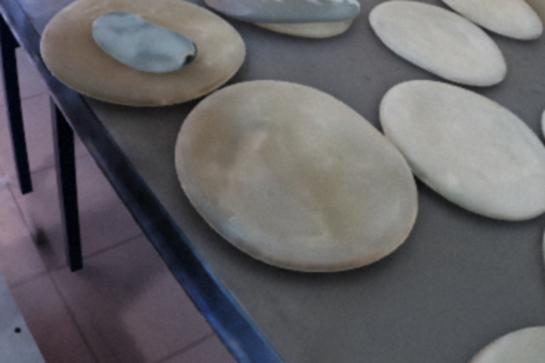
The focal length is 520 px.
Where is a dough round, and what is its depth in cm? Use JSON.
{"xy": [124, 84], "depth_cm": 34.0}
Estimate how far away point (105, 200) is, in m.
1.279
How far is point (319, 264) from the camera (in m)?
0.261
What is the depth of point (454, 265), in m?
0.289
